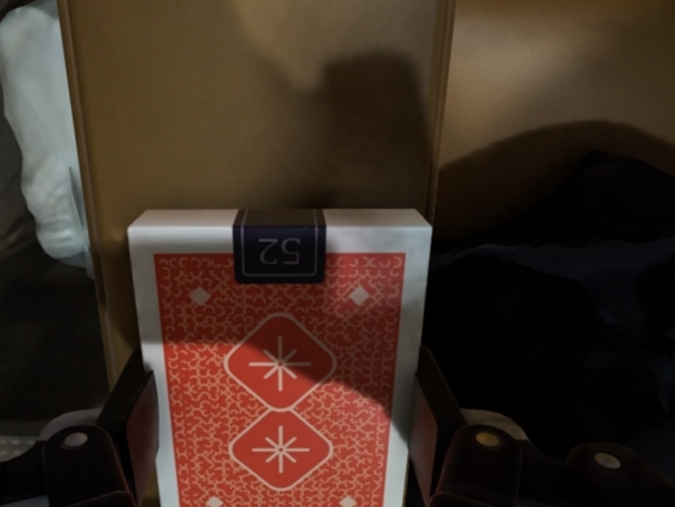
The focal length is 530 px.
<question>Can you estimate how far pixel [637, 332] is from pixel [537, 425]?
[a] 10.6 cm
[b] 22.8 cm</question>
<answer>[a] 10.6 cm</answer>
<question>Can you estimate how far pixel [383, 452] is from pixel [102, 373]?
[a] 55.6 cm
[b] 89.0 cm
[c] 142.4 cm
[d] 228.0 cm</question>
<answer>[a] 55.6 cm</answer>
<question>Can you estimate how far pixel [7, 447] is from pixel [178, 5]?
[a] 52.4 cm
[b] 110.6 cm
[c] 24.8 cm</question>
<answer>[b] 110.6 cm</answer>
<question>Which is further into the scene, pixel [537, 425] or pixel [383, 452]?
[a] pixel [537, 425]
[b] pixel [383, 452]</question>
<answer>[a] pixel [537, 425]</answer>
<question>Could you estimate how far pixel [216, 442] is from the camera?
[a] 12.9 cm
[b] 53.8 cm
[c] 20.7 cm
[d] 33.4 cm</question>
<answer>[a] 12.9 cm</answer>
<question>What's the depth of pixel [178, 5] in this frame?
[a] 6.2 cm
[b] 12.7 cm</question>
<answer>[b] 12.7 cm</answer>
<question>What's the difference between how far pixel [7, 447] is and how far pixel [637, 332] is from the camera?
[a] 60.3 cm
[b] 97.7 cm
[c] 37.3 cm
[d] 23.0 cm</question>
<answer>[a] 60.3 cm</answer>
<question>Find the depth of pixel [102, 373].
[a] 18.7 cm
[b] 59.7 cm
[c] 10.5 cm
[d] 33.4 cm</question>
<answer>[b] 59.7 cm</answer>
